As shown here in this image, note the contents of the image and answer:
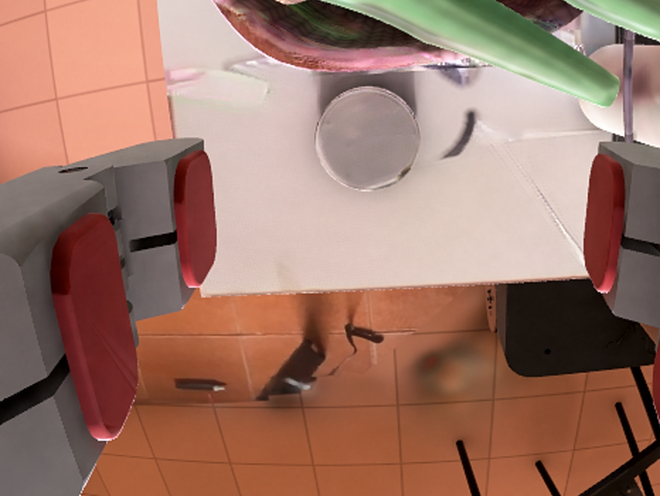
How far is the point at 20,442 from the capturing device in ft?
0.177

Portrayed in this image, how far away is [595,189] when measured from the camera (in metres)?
0.122

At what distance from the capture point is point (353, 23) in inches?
9.31

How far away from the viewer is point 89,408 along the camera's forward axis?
0.214 ft

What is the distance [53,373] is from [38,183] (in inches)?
1.43

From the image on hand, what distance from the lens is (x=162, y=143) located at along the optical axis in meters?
0.139

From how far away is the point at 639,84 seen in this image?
21.1cm

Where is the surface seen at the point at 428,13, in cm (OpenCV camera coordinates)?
(3.0, -7.5, 15.9)

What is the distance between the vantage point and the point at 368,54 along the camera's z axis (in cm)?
17.8

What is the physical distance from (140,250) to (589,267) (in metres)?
0.107

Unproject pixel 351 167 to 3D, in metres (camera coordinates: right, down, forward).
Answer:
(0.012, -0.043, 0.290)

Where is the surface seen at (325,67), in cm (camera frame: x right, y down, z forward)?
(-0.2, -6.3, 18.1)

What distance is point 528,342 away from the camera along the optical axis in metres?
0.928

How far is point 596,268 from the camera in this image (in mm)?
117
